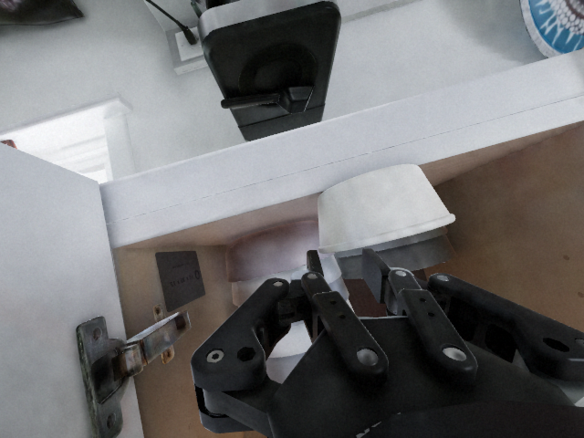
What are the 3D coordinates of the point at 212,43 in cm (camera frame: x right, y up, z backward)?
(-8.9, 19.6, -25.7)

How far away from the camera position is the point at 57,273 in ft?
0.39

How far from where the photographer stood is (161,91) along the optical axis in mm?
570

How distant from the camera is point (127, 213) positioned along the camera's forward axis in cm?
17.3

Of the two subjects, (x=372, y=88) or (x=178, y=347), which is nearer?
(x=178, y=347)

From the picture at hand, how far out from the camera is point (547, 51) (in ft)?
1.61

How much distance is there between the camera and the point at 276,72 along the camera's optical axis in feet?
1.07

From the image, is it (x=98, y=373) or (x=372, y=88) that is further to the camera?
(x=372, y=88)

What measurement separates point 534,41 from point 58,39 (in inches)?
44.25

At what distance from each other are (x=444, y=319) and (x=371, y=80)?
593 mm

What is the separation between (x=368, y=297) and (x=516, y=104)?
385mm

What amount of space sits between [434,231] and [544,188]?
0.371 ft

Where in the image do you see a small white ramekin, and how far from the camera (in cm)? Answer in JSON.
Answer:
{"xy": [350, 213], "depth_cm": 14.0}

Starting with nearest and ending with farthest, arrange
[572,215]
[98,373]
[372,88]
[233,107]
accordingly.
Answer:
1. [98,373]
2. [572,215]
3. [233,107]
4. [372,88]

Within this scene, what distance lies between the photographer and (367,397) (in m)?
0.06

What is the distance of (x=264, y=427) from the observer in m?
0.07

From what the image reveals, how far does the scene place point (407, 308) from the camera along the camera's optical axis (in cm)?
9.2

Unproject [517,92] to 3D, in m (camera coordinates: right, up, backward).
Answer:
(0.159, 0.089, -0.165)
